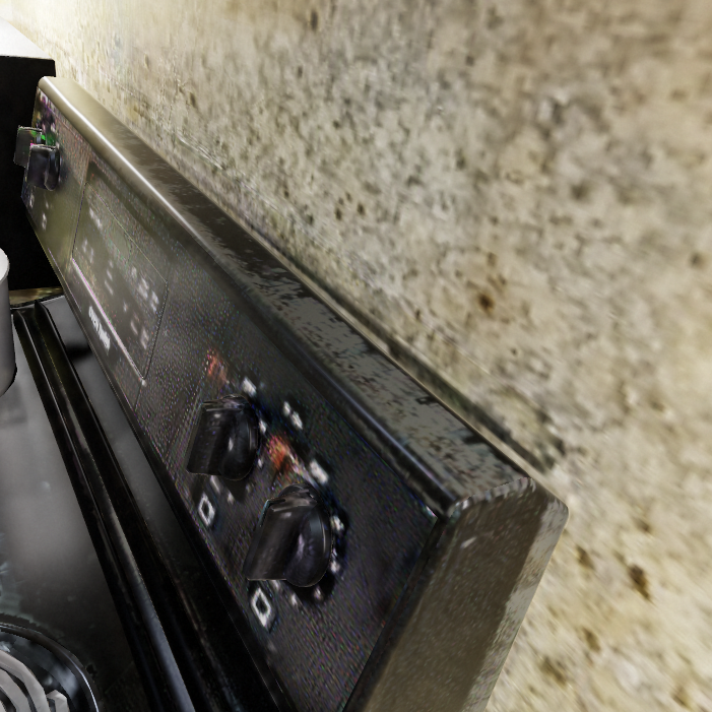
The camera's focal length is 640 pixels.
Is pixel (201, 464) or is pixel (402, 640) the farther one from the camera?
Pixel (201, 464)
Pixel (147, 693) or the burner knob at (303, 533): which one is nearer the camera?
The burner knob at (303, 533)
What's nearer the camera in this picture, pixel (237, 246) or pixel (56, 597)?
Pixel (237, 246)
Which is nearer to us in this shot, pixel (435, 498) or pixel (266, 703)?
Pixel (435, 498)
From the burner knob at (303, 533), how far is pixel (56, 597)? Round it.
About 32 cm
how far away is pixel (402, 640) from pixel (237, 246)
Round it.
About 24 cm
